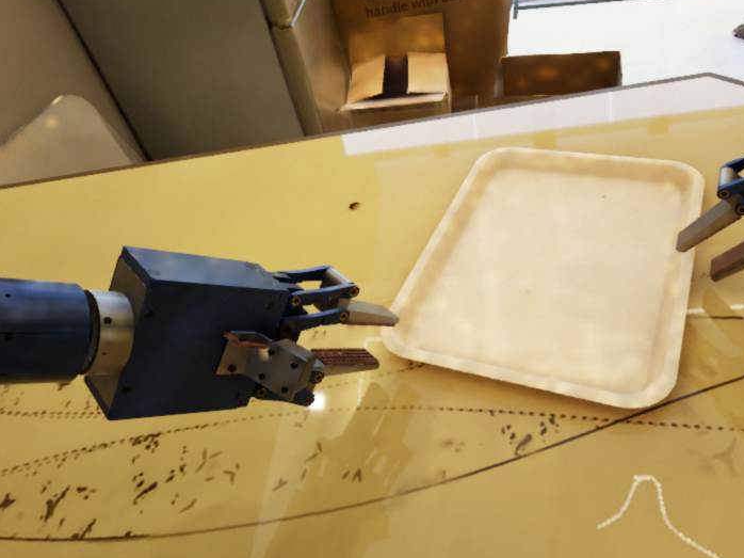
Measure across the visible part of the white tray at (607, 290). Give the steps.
Actual size ≈ 22.9 cm
Opposite edges: (422, 252), (689, 290)
Size in pixels = √((689 − 422)² + (290 − 252)²) = 270 px
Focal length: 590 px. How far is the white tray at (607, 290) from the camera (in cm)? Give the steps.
Distance = focal length × actual size ÷ size in pixels = 590 × 22.9 ÷ 270 = 50.0 cm
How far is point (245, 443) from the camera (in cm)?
44.2
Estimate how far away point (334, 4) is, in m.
1.841
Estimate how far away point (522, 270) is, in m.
0.530
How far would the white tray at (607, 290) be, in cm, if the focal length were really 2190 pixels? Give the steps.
Distance = focal length × actual size ÷ size in pixels = 2190 × 22.9 ÷ 270 = 185.7 cm
